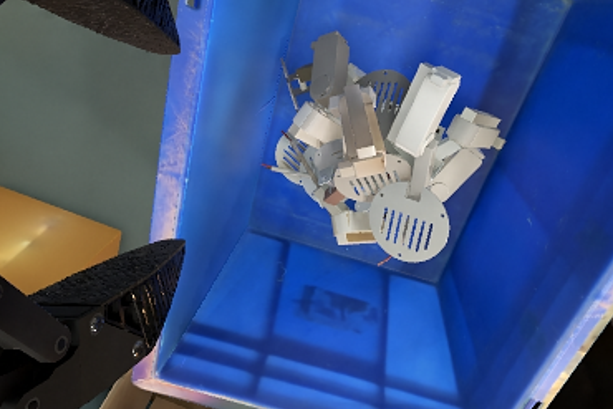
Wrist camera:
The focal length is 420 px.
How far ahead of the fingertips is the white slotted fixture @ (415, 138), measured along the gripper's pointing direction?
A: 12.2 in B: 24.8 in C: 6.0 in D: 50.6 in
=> C
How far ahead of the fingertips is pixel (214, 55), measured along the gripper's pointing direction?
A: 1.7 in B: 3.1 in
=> A
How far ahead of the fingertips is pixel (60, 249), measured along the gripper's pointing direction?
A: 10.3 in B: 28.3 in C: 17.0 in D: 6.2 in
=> A
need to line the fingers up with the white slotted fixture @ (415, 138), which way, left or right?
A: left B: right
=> B
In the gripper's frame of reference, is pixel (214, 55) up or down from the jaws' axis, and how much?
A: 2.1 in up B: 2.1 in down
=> A
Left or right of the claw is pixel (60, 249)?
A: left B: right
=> A
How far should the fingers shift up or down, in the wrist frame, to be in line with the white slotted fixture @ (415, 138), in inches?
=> 0.3 in up
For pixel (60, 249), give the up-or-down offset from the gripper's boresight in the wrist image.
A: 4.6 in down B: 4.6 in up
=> A
